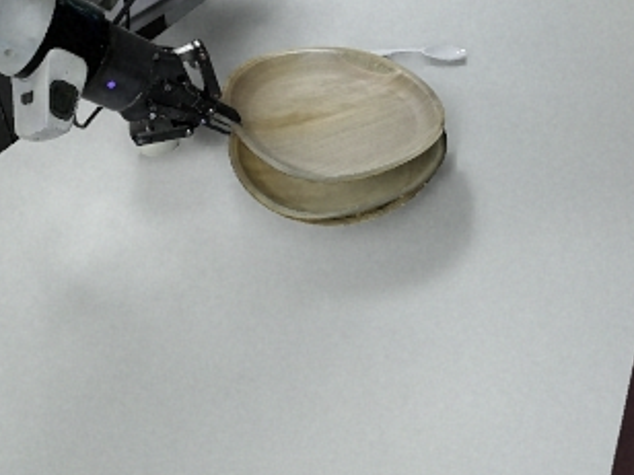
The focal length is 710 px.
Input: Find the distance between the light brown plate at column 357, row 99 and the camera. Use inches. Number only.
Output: 33.8
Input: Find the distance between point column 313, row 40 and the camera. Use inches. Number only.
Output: 41.6
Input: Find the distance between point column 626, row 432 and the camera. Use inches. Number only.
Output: 36.9
